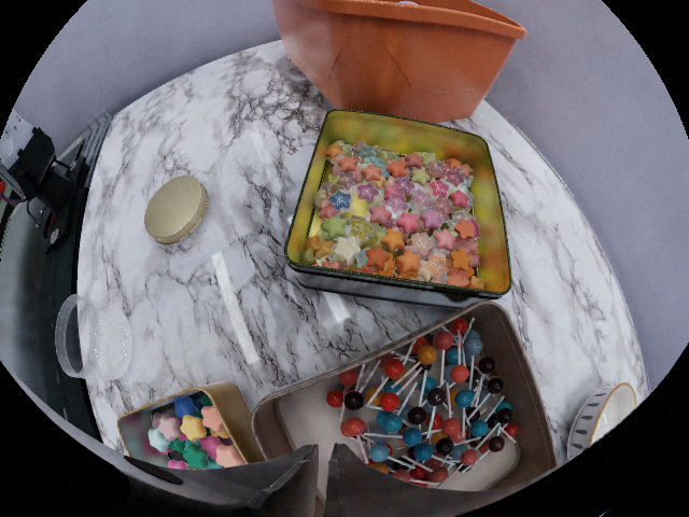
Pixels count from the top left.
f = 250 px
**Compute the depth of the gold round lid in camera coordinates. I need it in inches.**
8.9 in

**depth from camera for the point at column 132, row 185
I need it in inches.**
10.2 in

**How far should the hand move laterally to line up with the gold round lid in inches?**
left by 7.3 in

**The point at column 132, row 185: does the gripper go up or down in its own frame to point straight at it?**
up

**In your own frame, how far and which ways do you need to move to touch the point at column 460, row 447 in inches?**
right by 4.0 in, down by 3.9 in, forward by 2.4 in

